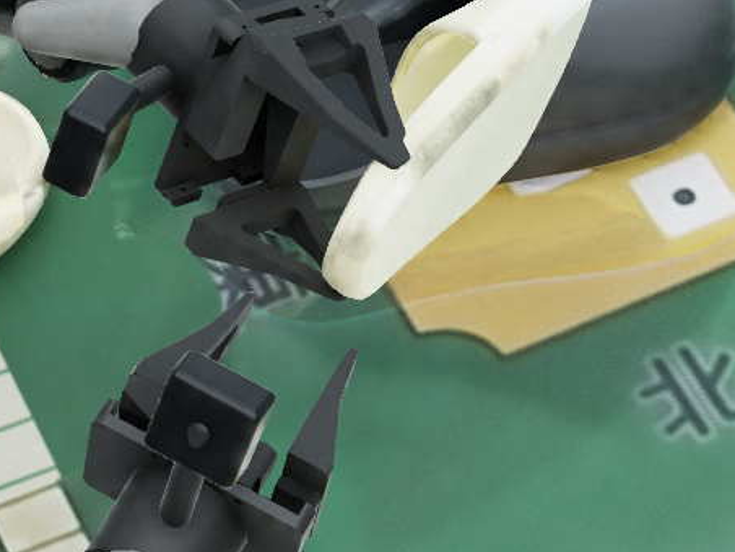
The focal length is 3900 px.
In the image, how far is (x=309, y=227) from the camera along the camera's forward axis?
5.861 ft

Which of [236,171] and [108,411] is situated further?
[236,171]

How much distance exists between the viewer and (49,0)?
1.807 m

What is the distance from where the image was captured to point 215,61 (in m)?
1.733

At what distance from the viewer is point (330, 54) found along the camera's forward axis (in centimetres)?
173.3

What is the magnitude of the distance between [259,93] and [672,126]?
1.289ft

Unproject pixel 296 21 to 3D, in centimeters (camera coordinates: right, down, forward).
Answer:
(-3.1, -11.2, 172.7)

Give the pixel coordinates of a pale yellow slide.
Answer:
(464,145)

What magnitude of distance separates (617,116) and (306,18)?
36.1 centimetres

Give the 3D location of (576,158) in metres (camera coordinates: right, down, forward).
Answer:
(0.110, -0.062, 2.064)

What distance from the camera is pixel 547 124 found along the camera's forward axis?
6.711 feet

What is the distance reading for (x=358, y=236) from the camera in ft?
5.603

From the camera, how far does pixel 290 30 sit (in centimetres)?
172.1

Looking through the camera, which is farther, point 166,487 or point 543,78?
point 543,78

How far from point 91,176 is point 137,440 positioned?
0.435ft

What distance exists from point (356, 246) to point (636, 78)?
0.377m

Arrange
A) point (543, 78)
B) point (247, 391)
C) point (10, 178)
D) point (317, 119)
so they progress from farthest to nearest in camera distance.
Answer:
1. point (10, 178)
2. point (543, 78)
3. point (317, 119)
4. point (247, 391)

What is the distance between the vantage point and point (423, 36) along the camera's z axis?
181.5 centimetres
